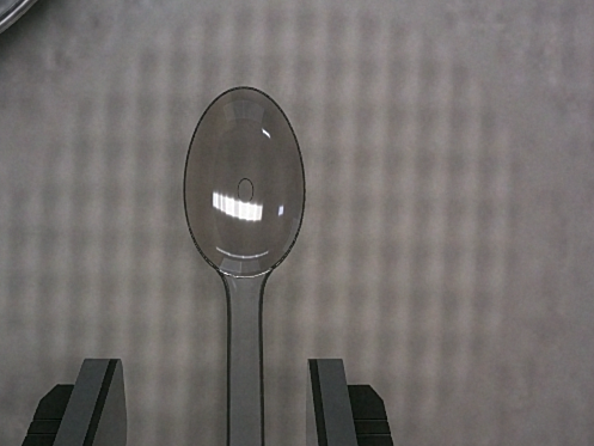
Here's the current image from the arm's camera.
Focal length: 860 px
Quick one: depth of the transparent spoon at (256, 160), in centimetres? Tell me briefly.

21.6 cm from the camera.

Quick one: depth of the spot at (354, 434), in centimetres? Tell me briefly.

14.7 cm from the camera.

Quick one: depth of the spot at (31, 433), in centimetres? Tell me briefly.

15.1 cm from the camera.

Quick one: depth of the spot at (38, 431), in centimetres? Tell me briefly.

15.2 cm from the camera.

Quick one: depth of the spot at (116, 373), in centimetres? Tell me briefly.

16.4 cm from the camera.

Quick one: depth of the spot at (79, 379), in centimetres? Tell me briefly.

15.9 cm from the camera.

What is the distance between the camera and the spot at (112, 423), in centimetres? Tell me briefly.

16.1 cm, roughly.

